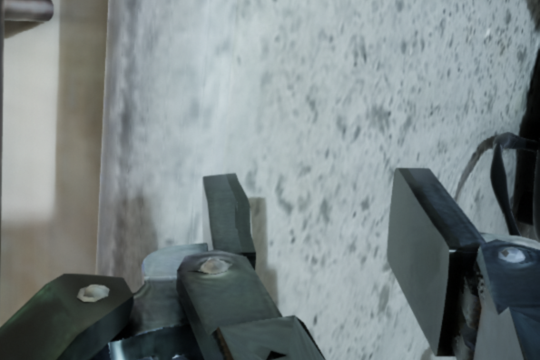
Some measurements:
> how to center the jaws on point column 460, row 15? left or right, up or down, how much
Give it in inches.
right: 3.4 and up: 0.3
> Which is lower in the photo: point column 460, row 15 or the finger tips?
the finger tips
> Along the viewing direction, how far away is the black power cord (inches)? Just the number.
13.1
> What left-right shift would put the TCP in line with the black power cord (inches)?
right: 4.1
